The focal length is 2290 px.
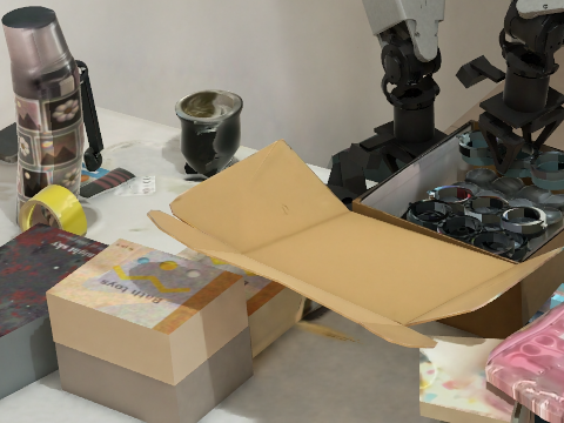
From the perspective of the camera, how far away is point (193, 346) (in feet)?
9.120

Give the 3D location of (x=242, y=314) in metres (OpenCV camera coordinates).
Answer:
(-0.049, 0.128, 2.853)

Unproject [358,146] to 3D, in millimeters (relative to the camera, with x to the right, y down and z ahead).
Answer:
(106, -90, 3161)

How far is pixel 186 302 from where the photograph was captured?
279.0 centimetres

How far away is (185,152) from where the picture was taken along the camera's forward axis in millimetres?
3326

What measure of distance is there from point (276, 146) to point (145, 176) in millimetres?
447

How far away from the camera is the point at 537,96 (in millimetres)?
2945

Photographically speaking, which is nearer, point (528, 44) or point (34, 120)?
point (528, 44)

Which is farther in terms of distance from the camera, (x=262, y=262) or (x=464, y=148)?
(x=464, y=148)

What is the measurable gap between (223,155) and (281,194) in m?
0.397

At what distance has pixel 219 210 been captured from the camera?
9.378 ft

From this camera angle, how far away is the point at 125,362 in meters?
2.805

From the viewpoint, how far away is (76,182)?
10.596ft

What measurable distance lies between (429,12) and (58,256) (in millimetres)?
604

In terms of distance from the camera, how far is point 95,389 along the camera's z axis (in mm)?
2869

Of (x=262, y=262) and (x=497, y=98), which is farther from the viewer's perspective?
(x=497, y=98)

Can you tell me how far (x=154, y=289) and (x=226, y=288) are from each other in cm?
8.9

